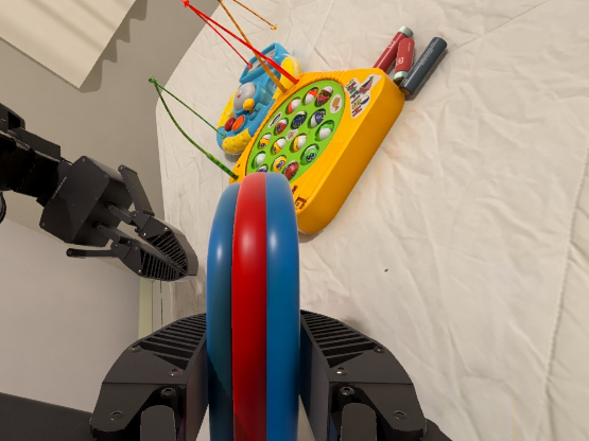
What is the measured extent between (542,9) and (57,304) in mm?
1866

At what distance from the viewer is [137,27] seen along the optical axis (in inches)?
60.87

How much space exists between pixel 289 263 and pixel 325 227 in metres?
0.24

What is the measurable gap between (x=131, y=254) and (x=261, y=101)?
282mm

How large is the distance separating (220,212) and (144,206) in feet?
0.85

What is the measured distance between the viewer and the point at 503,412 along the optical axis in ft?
0.67

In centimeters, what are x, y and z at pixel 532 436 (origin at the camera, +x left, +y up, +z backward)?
(-10.5, -9.7, -19.1)

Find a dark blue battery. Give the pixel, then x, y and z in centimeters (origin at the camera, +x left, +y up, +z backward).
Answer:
[428,53], at (-11.0, 13.9, -34.8)

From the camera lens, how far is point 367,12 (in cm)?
48.6

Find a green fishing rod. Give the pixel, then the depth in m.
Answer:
(151, 80), 0.355 m

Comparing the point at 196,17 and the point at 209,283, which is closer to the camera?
the point at 209,283

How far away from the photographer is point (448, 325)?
0.24 meters

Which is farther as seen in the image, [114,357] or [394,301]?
[114,357]

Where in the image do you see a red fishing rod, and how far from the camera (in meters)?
(294, 80), 0.457 meters

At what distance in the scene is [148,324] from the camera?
1.95 meters

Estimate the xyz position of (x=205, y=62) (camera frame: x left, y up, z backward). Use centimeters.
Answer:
(21.5, 38.0, -94.6)

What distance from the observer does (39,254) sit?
5.810 ft

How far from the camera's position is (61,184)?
14.35 inches

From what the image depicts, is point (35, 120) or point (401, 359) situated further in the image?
point (35, 120)

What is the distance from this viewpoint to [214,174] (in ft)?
1.95
